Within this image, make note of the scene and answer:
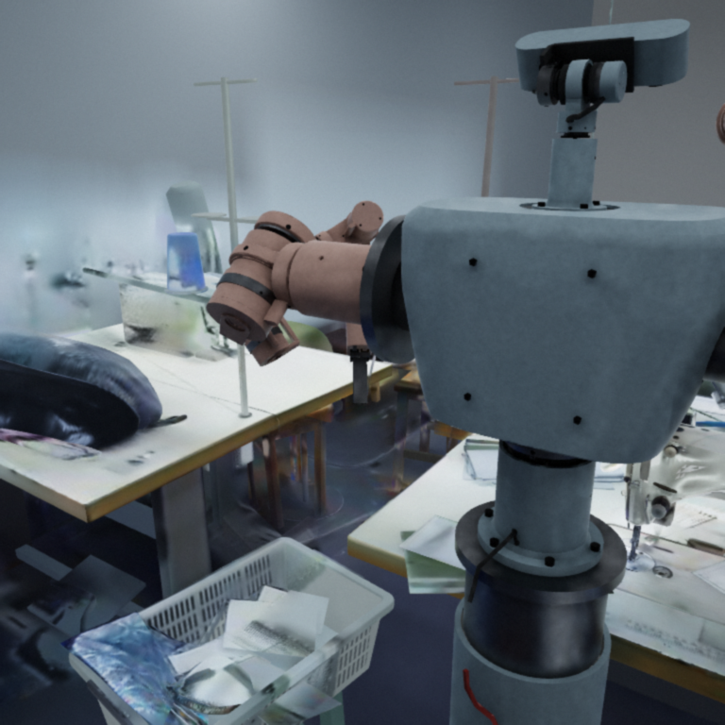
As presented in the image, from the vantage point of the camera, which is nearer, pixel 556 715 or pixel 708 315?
pixel 708 315

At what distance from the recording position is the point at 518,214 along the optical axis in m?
0.572

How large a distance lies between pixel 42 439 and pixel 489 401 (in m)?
1.194

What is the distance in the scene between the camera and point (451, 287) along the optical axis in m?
0.617

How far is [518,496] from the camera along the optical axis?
68.7cm

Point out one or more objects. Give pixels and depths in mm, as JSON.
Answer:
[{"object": "blue tapered cylinder", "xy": [189, 279], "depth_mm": 1576}]

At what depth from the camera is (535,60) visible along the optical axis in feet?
2.098

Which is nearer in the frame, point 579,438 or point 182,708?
point 579,438

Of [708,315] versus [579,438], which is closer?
[708,315]

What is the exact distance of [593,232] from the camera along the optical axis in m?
0.536

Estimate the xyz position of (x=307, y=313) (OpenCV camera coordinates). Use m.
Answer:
(-0.067, -0.059, 0.808)

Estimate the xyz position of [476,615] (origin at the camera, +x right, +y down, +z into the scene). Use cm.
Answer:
(12.5, 27.9, 73.6)

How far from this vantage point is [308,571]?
1.449 m

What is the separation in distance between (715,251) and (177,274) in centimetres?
128.1

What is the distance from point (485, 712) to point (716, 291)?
48.3 centimetres

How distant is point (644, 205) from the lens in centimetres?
64.4

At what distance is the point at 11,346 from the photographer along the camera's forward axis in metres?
1.777

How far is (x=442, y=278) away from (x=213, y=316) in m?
0.351
